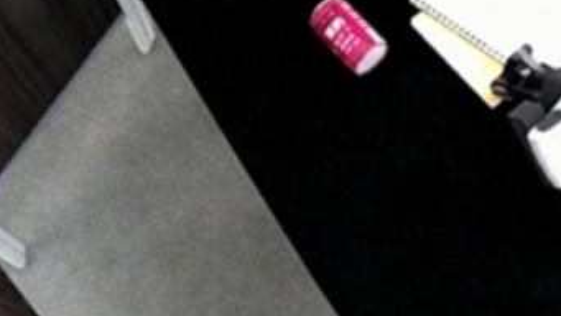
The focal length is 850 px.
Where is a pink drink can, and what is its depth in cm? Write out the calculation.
Position in the image: (369, 48)
Edges: (320, 4), (376, 65)
Span in pixels = √((376 - 320)² + (65 - 4)²) = 83 px
Physical span ≈ 9.8 cm
Depth = focal length · physical span / span in pixels = 850 · 9.8 / 83 = 100.4 cm
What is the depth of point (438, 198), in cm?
95.9
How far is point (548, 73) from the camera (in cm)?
87.6
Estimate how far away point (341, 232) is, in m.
0.943
